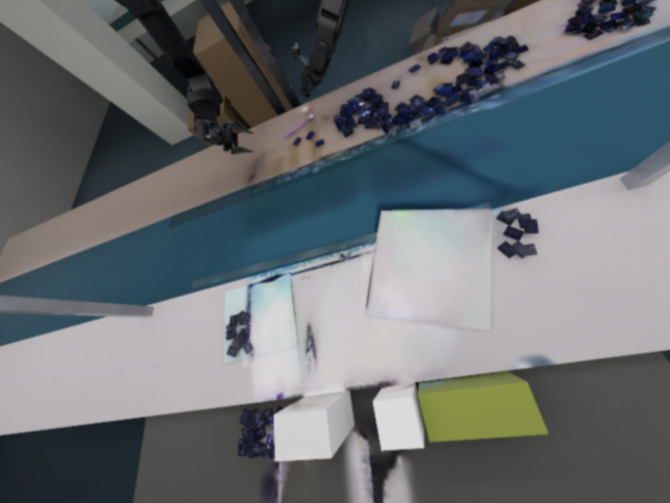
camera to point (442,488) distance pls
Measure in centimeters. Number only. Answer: 54.1
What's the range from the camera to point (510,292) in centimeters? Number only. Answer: 57.4
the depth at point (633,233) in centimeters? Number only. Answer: 50.9
